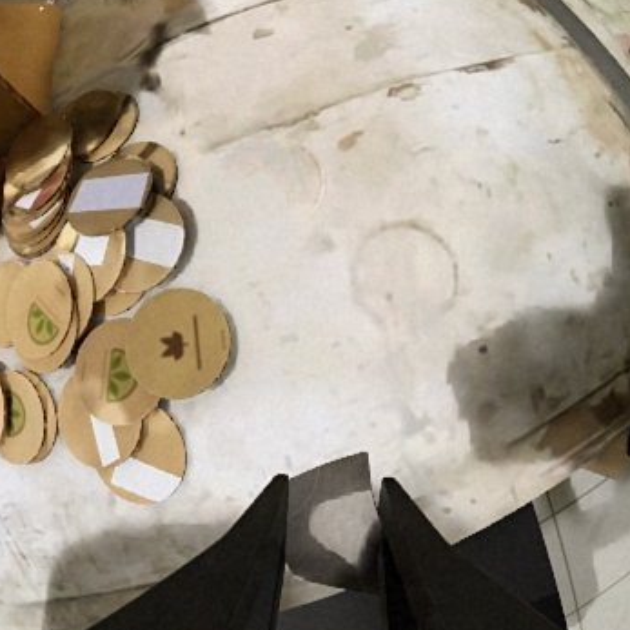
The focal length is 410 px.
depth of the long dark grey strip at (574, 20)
219mm
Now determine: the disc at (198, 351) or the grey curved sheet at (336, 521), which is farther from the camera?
The disc
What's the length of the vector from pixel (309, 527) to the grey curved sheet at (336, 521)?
7mm
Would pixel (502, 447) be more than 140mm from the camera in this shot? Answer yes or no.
Yes
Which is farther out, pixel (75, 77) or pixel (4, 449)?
Pixel (75, 77)
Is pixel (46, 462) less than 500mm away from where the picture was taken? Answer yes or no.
Yes
